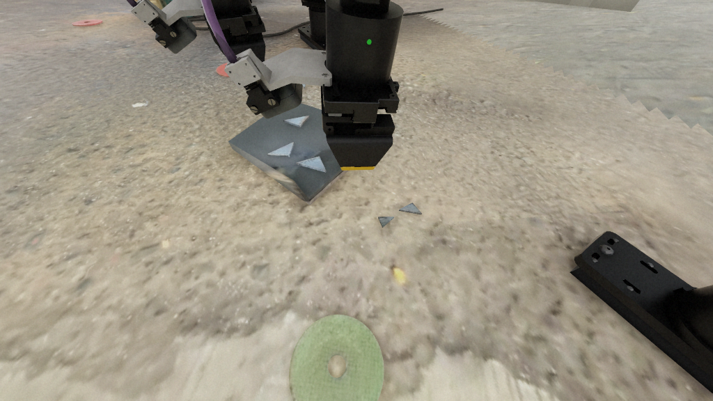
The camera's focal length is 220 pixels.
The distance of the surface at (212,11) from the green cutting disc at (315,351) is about eleven inches.
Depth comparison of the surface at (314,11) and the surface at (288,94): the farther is the surface at (314,11).
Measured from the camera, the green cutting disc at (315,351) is eight inches away.
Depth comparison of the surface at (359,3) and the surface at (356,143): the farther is the surface at (356,143).
